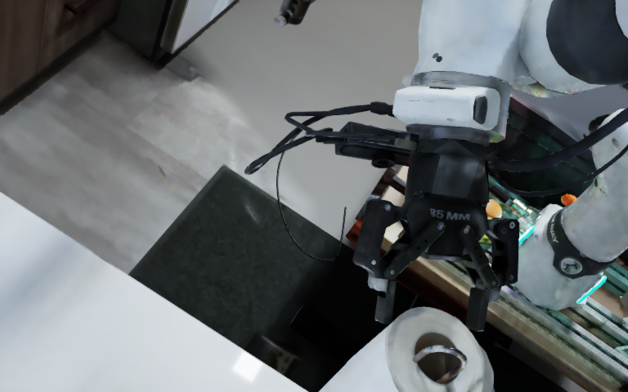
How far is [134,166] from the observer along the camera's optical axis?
2.077 metres

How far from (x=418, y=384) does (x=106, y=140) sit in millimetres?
1693

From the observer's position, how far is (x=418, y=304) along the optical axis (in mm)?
1992

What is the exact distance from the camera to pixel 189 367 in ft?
2.796

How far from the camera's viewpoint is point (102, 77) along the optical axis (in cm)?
222.6

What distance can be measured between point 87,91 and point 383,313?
1776 mm

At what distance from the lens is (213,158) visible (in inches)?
86.77

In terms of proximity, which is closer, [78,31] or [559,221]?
[559,221]

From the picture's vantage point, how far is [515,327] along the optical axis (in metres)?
1.265

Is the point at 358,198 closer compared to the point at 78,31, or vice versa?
the point at 78,31

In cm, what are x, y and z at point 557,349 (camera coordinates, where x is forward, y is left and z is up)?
(127.0, -42.7, -27.1)

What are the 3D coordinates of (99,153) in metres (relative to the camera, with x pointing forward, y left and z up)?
(2.058, 0.611, 0.122)

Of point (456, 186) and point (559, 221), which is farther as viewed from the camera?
point (559, 221)

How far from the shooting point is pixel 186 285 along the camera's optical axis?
6.255 ft

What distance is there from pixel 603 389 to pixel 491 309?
0.236 metres

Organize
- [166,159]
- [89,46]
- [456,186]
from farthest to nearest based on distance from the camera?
[89,46]
[166,159]
[456,186]

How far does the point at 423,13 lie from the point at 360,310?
1521 millimetres

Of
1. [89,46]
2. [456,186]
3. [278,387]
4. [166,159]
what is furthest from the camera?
[89,46]

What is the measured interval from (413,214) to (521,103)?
2.542 feet

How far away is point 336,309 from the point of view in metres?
2.041

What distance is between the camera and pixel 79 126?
6.847 ft

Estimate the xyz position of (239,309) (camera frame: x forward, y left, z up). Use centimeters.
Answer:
(192.6, 19.7, -30.2)

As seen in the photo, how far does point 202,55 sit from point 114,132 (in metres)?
0.484
